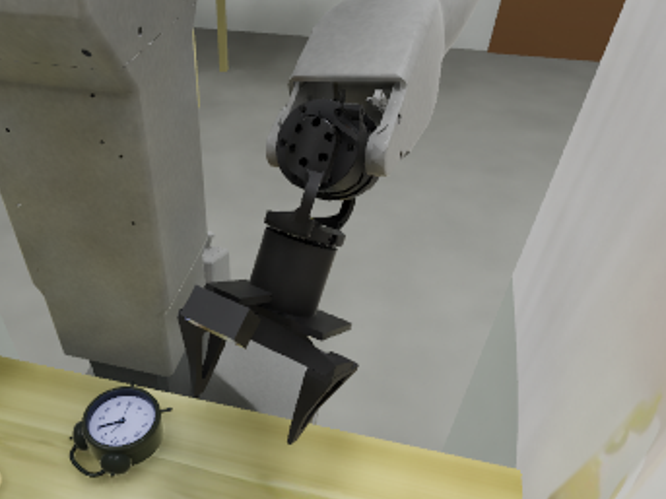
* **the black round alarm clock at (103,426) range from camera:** 0.579 m
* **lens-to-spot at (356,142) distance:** 0.400 m
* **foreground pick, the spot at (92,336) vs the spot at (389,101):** the spot at (389,101)
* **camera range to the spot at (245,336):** 0.358 m
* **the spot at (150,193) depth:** 0.562 m
